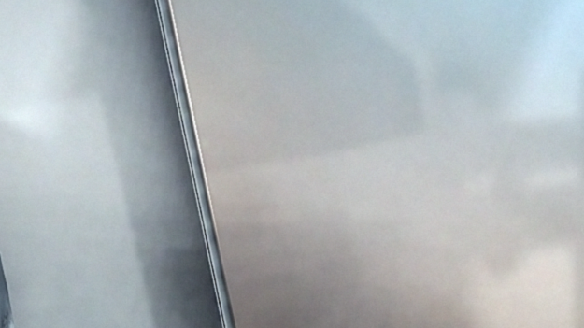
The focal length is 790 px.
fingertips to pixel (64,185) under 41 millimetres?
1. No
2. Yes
1.
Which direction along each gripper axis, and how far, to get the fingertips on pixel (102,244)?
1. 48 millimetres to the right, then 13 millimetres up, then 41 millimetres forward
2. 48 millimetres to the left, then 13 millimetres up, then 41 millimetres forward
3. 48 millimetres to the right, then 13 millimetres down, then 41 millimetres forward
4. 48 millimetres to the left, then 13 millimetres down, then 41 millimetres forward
4.
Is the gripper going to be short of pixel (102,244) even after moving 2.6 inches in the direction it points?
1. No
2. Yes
1.
